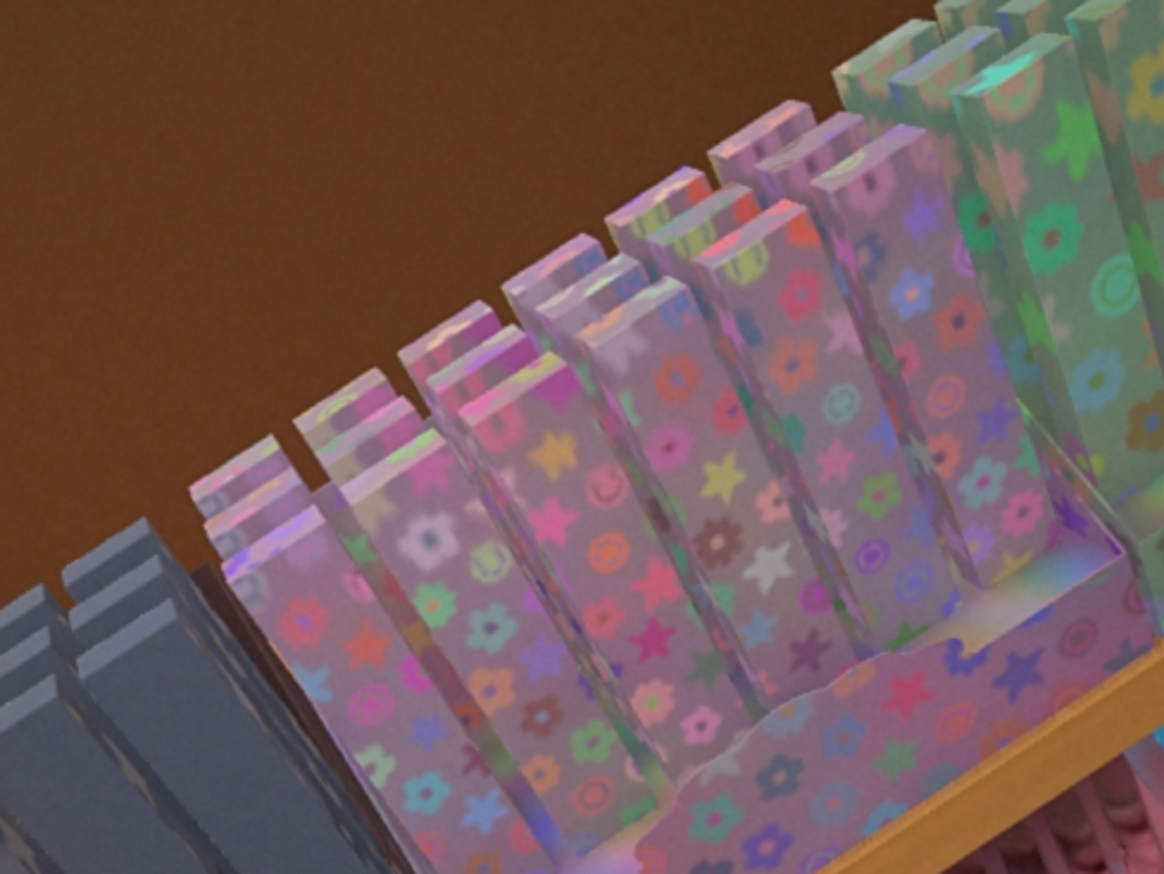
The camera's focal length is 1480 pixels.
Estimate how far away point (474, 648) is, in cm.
39.9
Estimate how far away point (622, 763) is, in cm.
43.0
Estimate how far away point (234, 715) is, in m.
0.39
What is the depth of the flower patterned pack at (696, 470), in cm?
39.6
